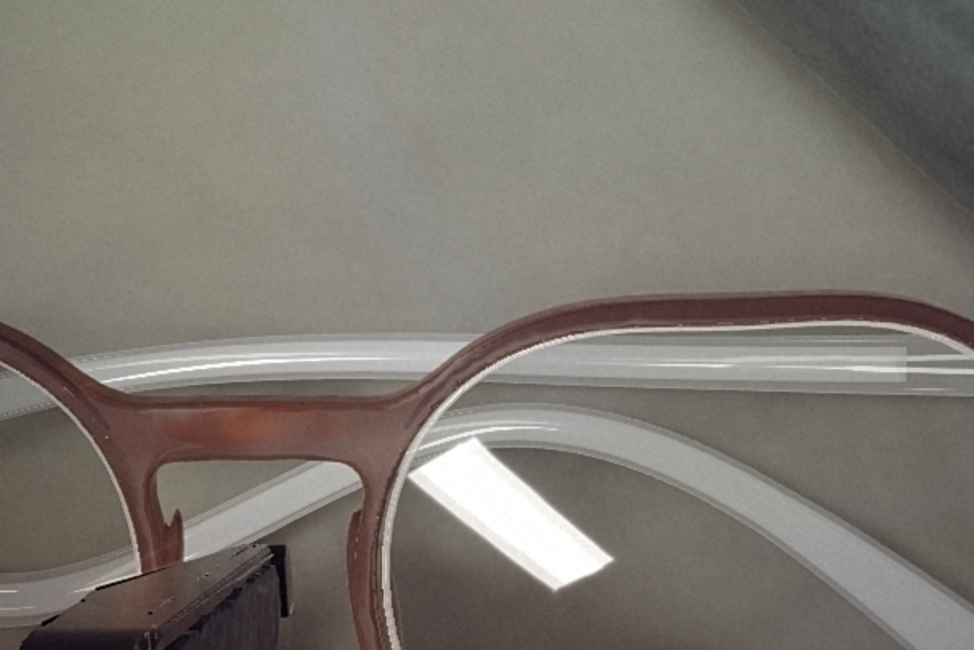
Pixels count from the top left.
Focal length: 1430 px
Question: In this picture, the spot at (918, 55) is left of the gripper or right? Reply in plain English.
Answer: Right for the spot at (918, 55).

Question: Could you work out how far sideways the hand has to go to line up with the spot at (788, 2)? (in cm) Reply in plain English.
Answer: About 1 cm to the right, I think.

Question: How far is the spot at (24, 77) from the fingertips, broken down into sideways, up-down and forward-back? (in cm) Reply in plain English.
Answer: It's 6 cm to the left, 3 cm up and 4 cm forward.

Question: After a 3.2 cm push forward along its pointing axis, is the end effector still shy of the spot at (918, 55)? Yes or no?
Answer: No.

